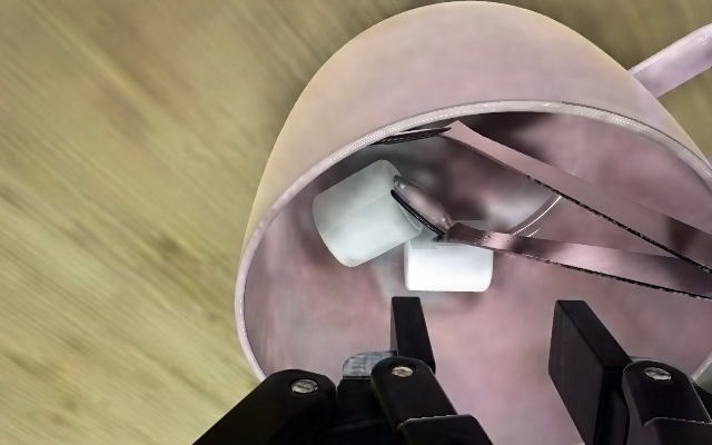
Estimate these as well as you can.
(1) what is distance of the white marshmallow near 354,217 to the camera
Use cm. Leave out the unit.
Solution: 21.4
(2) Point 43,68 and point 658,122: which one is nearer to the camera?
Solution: point 658,122
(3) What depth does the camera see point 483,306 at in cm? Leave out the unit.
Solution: 24.7
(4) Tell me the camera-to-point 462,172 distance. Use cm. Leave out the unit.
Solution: 23.4
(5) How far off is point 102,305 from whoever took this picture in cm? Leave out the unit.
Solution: 28.9
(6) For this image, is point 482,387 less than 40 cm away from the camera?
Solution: Yes.
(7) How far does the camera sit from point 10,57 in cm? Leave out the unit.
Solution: 21.8
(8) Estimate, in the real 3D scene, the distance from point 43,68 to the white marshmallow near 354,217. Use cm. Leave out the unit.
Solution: 11.5
